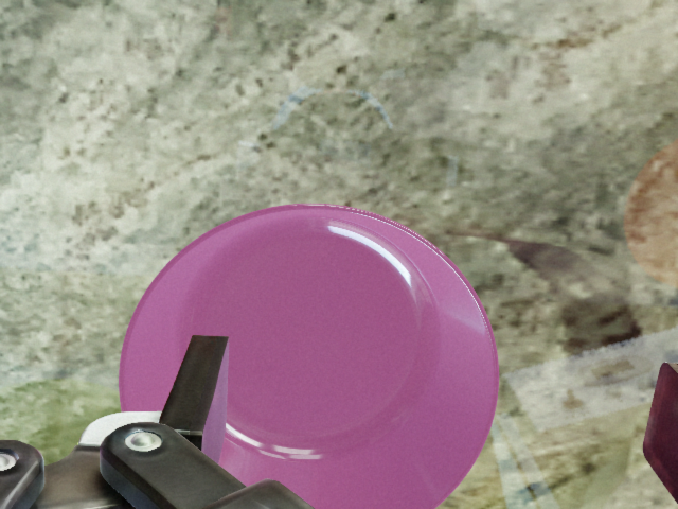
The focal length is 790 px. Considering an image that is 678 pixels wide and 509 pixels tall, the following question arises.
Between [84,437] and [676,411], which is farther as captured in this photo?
[676,411]

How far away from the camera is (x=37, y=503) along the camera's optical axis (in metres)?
0.105

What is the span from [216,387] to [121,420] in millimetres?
17

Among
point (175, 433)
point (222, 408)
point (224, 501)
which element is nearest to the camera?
point (224, 501)

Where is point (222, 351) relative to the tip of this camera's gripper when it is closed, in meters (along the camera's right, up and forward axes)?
(-0.041, 0.006, -0.027)

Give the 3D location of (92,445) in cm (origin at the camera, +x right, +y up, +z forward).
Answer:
(-3.7, -2.9, 11.9)

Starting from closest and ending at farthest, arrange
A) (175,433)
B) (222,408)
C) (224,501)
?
(224,501) < (175,433) < (222,408)

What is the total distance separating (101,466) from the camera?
0.356ft

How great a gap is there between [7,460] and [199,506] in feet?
0.090

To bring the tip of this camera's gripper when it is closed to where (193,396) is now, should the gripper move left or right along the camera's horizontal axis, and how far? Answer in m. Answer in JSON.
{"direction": "left", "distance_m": 0.044}

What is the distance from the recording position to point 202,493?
0.100 metres

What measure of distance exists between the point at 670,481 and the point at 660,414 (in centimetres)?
1.3

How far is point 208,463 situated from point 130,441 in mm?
12

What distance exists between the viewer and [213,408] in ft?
0.432

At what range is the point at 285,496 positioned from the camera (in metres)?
0.094

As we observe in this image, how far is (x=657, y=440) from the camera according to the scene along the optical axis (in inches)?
6.22

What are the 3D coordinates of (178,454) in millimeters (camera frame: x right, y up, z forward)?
(-22, -27, 108)

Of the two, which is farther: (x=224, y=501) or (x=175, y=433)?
(x=175, y=433)

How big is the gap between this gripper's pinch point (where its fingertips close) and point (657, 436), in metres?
0.047

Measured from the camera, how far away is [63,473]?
0.365 feet

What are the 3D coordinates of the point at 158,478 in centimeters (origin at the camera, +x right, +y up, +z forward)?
(-2.3, -2.9, 10.2)

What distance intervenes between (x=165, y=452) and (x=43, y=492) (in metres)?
0.017

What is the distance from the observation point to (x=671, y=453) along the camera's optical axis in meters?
0.152

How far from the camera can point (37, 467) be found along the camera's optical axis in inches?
4.07

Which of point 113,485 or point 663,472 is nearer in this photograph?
point 113,485
